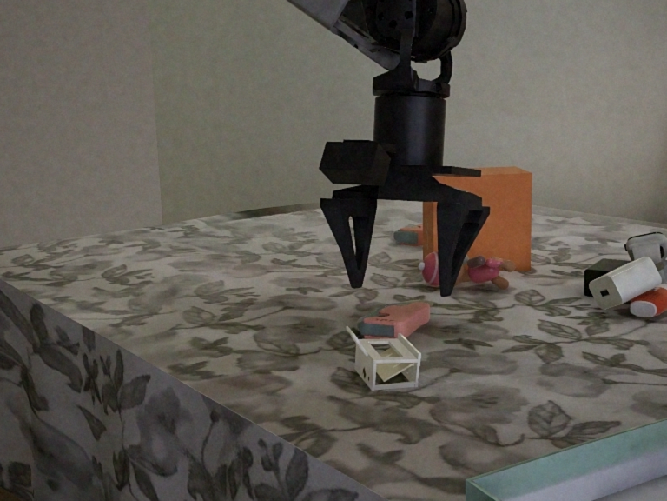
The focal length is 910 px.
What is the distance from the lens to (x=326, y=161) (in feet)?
2.129

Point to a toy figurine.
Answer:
(489,266)

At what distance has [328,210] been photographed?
2.387ft

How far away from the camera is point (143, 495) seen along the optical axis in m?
0.689

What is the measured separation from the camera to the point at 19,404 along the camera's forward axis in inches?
37.87

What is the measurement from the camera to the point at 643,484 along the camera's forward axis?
45.2cm

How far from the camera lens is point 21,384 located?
947 mm

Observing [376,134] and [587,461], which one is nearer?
[587,461]

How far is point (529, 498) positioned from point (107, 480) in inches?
17.74

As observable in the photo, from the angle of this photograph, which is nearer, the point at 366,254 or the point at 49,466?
the point at 366,254

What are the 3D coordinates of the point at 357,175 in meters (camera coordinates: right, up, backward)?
(0.017, 0.053, -0.643)

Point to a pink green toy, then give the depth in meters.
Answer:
(374, 323), 0.700 meters

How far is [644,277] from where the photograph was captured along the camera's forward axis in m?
0.751

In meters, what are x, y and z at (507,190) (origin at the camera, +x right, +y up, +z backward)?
(0.174, 0.060, -0.907)

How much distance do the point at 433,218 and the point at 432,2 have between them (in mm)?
271

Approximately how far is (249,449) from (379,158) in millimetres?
221

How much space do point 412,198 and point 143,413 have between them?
260mm

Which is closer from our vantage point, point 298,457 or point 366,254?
point 298,457

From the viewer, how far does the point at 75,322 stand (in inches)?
30.88
